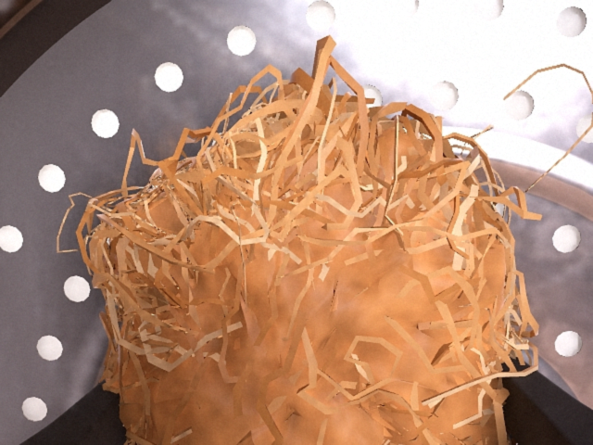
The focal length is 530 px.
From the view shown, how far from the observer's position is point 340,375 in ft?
0.28

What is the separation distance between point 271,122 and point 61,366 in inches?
3.03

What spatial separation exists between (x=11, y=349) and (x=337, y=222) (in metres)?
0.09

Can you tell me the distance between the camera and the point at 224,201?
8.6 cm

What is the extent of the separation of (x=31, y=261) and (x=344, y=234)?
7.6cm

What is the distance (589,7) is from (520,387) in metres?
0.08

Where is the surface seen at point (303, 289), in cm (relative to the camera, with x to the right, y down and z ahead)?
(0.1, 1.0, 8.3)

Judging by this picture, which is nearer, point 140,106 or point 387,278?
point 387,278

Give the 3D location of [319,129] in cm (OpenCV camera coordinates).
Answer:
(0.4, -1.5, 8.5)

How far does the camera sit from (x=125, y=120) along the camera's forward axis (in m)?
0.11

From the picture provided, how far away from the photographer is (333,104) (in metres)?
0.08

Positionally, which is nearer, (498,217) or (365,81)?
(498,217)

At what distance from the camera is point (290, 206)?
83 mm

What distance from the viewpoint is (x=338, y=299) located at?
0.272 ft

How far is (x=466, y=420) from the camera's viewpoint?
87 millimetres

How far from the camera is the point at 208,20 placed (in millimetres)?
111

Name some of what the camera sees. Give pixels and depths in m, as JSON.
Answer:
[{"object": "golden-brown stringy block", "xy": [248, 324], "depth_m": 0.084}]
